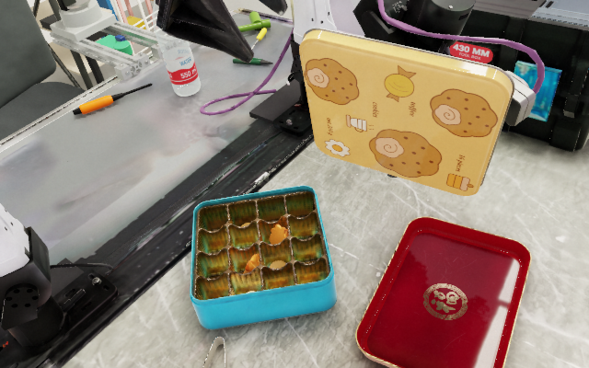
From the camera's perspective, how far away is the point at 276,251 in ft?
2.37

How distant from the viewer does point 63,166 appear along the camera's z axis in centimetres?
98.2

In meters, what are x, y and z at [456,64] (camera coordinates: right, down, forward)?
(0.128, -0.094, 0.409)

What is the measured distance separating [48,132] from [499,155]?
888 mm

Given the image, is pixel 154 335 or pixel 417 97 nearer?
pixel 417 97

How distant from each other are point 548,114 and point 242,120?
54.0 cm

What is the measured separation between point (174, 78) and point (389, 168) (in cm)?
66.5

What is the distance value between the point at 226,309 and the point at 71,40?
1002mm

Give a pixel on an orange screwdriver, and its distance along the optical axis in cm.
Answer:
[105,99], 112.1 cm

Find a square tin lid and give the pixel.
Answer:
(442, 138)

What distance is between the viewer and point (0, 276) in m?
0.57

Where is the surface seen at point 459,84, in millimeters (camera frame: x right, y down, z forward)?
(132, -80, 414)

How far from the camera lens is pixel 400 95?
45.5cm

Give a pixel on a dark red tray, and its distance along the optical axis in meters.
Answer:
(442, 277), 0.690 meters

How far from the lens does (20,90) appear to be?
1760 mm

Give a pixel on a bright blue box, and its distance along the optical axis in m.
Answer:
(294, 295), 0.646 m

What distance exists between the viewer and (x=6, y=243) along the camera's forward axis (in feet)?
1.83

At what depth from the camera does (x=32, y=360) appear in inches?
25.60

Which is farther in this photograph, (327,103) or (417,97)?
(327,103)

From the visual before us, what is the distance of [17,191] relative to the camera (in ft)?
3.09

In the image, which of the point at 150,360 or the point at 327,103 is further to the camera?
the point at 150,360
